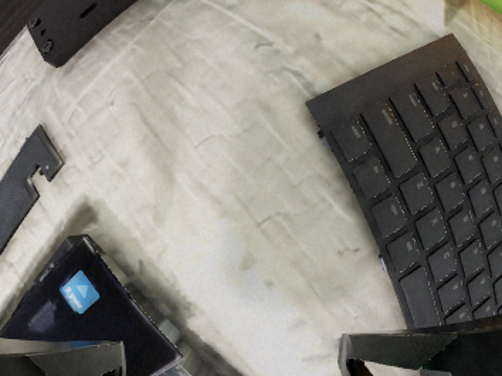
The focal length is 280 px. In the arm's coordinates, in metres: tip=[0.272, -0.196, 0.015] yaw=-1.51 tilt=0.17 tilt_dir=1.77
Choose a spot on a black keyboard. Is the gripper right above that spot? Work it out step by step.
Black keyboard: pixel (437, 149)
Going straight down, the gripper lands at: (245, 319)
Offset right in the picture ~ 0.101 m
Offset up in the picture ~ 0.084 m
Picture right, in the arm's axes = (cos(yaw), sin(yaw)) = (cos(-1.51), sin(-1.51)) = (0.061, -0.998)
Picture up, in the arm's axes = (-sin(yaw), cos(yaw)) = (0.998, 0.061)
Move = offset right * picture right + offset up * picture up = 0.101 * (0.061, -0.998) + 0.084 * (0.998, 0.061) = (0.090, -0.096) m
New position = tip + move = (0.272, -0.196) + (0.090, -0.096) = (0.362, -0.292) m
Length of the move = sqrt(0.090**2 + (-0.096)**2) = 0.132 m
Lined up (within 0.02 m)? 0.132 >= 0.02, so no
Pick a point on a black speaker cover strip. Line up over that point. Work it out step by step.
Black speaker cover strip: pixel (36, 148)
Going straight down, the gripper lands at: (245, 319)
Offset right in the picture ~ -0.131 m
Offset up in the picture ~ 0.093 m
Picture right, in the arm's axes = (cos(yaw), sin(yaw)) = (cos(-1.51), sin(-1.51)) = (0.061, -0.998)
Picture up, in the arm's axes = (-sin(yaw), cos(yaw)) = (0.998, 0.061)
Move = offset right * picture right + offset up * picture up = -0.131 * (0.061, -0.998) + 0.093 * (0.998, 0.061) = (0.085, 0.136) m
New position = tip + move = (0.272, -0.196) + (0.085, 0.136) = (0.357, -0.060) m
Length of the move = sqrt(0.085**2 + 0.136**2) = 0.160 m
Lined up before moving (within 0.02 m)? 0.160 >= 0.02, so no
